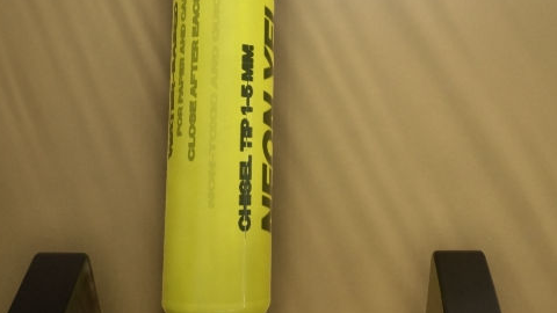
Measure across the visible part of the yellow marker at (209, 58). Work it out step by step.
Real size: about 1.6 cm
Opposite edges: (171, 58), (273, 60)
Size in pixels = sqrt((273 - 171)^2 + (60 - 58)^2) = 102 px
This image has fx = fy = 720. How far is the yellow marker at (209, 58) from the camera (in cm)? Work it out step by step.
Distance = focal length * real size / size in pixels = 720 * 1.6 / 102 = 11.3 cm
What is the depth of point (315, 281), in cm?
12.3
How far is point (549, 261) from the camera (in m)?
0.125
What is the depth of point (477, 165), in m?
0.128
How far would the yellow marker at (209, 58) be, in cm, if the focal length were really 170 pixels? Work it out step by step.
Distance = focal length * real size / size in pixels = 170 * 1.6 / 102 = 2.7 cm
